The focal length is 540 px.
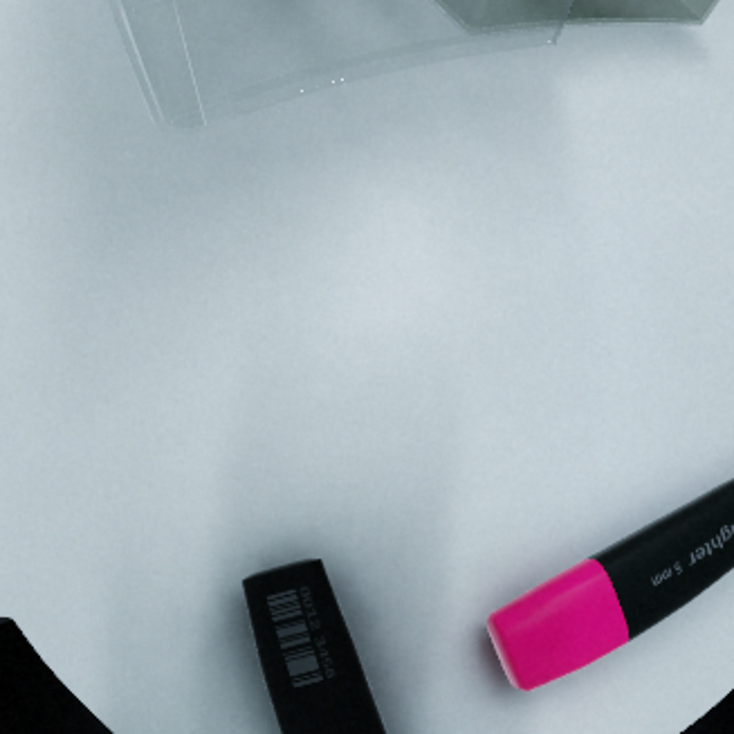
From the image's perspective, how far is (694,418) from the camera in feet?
0.482

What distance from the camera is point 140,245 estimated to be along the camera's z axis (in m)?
0.155

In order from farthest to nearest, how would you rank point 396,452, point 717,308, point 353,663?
point 717,308, point 396,452, point 353,663

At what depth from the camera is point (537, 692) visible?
0.119m

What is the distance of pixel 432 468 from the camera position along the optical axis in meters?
0.138

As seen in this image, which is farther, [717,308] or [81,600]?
[717,308]

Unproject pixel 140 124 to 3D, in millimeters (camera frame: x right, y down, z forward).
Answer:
(-82, -91, 173)

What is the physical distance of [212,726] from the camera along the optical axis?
0.112 metres

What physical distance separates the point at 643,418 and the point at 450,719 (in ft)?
0.336

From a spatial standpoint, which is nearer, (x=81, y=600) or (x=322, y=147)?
(x=81, y=600)

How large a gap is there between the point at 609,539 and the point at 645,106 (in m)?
0.181

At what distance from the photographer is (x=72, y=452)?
13.3cm

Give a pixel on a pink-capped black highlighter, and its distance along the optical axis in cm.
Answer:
[714, 519], 12.1 cm

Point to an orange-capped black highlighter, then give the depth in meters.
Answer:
(335,723), 0.101 meters

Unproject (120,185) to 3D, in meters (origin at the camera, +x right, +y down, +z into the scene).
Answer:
(-0.083, -0.064, 0.163)

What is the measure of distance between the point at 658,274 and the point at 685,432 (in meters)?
0.055

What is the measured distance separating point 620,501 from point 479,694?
67mm

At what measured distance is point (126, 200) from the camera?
161mm

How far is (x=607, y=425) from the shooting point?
0.144m
